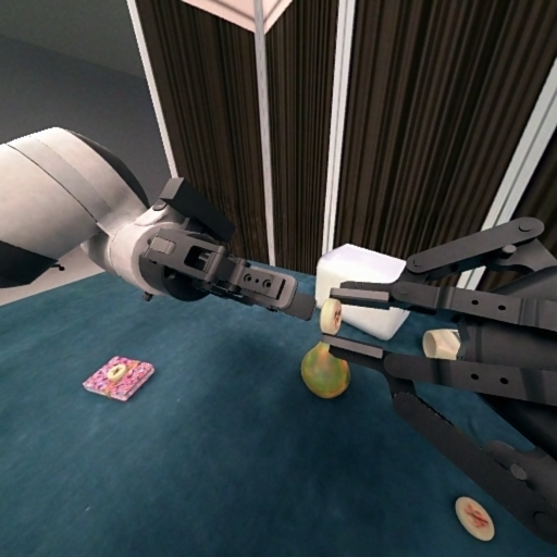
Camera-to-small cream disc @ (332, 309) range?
14 centimetres

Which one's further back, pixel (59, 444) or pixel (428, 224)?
Pixel (428, 224)

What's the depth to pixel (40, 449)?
26 centimetres

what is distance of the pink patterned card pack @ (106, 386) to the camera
31 centimetres

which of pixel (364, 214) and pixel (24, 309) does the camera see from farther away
Pixel (364, 214)

